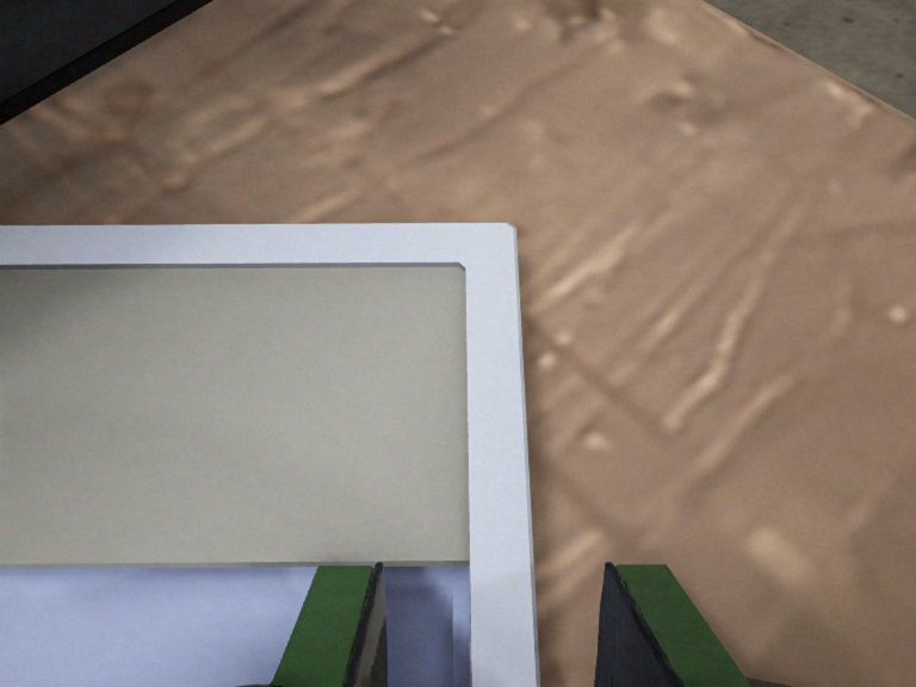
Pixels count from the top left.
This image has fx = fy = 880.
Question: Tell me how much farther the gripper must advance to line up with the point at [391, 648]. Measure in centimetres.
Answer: 1.2 centimetres

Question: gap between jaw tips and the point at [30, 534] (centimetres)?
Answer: 6.8 centimetres

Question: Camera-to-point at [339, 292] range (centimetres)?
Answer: 15.0 centimetres

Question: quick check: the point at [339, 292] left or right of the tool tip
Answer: Left

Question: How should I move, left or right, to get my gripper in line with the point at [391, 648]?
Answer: Left

